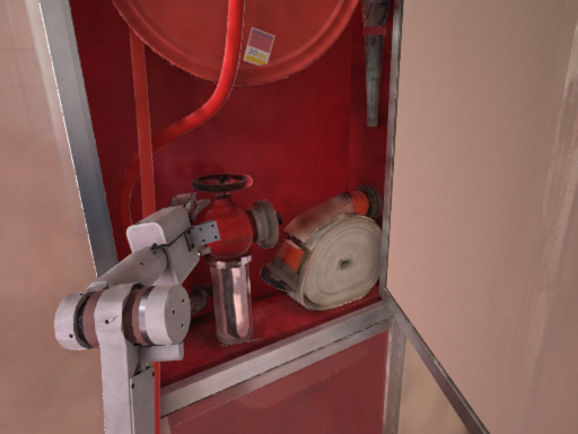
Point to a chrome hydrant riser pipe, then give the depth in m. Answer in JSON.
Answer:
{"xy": [238, 306], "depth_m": 0.801}

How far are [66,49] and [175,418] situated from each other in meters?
0.64

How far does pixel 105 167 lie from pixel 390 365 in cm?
86.1

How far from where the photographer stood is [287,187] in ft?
3.17

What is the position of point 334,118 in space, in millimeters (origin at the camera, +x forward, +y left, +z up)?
(989, -121, 261)

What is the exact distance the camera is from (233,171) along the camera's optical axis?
2.882ft

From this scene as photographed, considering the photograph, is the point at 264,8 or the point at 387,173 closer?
the point at 264,8

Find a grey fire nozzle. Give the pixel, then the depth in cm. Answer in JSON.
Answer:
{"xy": [374, 71], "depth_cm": 83.7}

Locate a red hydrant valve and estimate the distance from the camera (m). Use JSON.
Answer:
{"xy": [254, 228], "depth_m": 0.775}

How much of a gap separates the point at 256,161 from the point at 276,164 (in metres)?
0.05

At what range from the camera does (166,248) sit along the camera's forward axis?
0.42 m

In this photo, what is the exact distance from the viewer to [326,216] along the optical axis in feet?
2.91

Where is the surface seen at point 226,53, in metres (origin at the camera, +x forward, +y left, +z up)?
(0.555, 0.093, 0.242)

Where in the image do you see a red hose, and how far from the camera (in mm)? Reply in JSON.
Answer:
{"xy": [136, 44], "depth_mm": 592}

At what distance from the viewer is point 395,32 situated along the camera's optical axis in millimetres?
785

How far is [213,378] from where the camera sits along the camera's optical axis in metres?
0.73

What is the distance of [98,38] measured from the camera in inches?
26.67

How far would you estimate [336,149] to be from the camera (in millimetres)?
1020

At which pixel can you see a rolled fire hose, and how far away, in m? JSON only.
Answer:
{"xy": [343, 242], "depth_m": 0.904}

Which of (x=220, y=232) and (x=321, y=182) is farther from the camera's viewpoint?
(x=321, y=182)

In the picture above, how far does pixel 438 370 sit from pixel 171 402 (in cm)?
49.5

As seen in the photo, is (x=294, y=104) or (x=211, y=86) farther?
(x=294, y=104)
